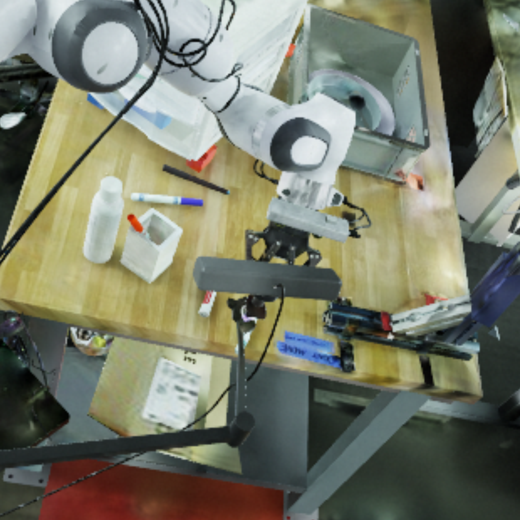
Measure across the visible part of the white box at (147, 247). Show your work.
Actual size ≈ 11.5 cm
Edges: (130, 270), (169, 219)
Size in the image = √((169 - 130)² + (270 - 219)²) = 64 px
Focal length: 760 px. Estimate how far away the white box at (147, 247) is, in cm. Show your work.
Depth = focal length · actual size / size in the image = 760 · 11.5 / 64 = 136.6 cm
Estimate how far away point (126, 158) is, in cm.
149.2
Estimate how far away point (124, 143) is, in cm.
151.4
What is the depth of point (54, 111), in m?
1.504
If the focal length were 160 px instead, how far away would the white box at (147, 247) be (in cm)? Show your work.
Depth = focal length · actual size / size in the image = 160 · 11.5 / 64 = 28.8 cm
